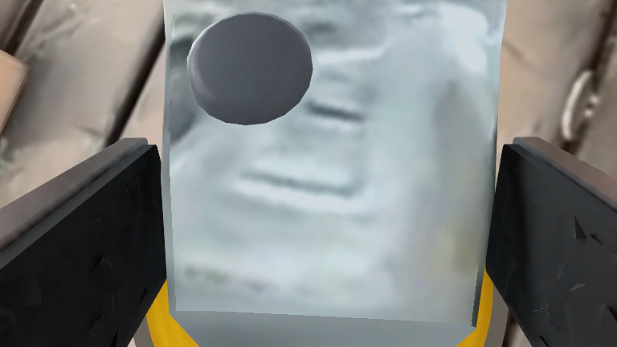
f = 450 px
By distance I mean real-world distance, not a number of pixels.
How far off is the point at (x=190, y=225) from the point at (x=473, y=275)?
0.039 m
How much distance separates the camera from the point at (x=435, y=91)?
0.064 m
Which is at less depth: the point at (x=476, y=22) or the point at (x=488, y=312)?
the point at (x=476, y=22)
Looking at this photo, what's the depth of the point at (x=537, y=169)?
0.061 m
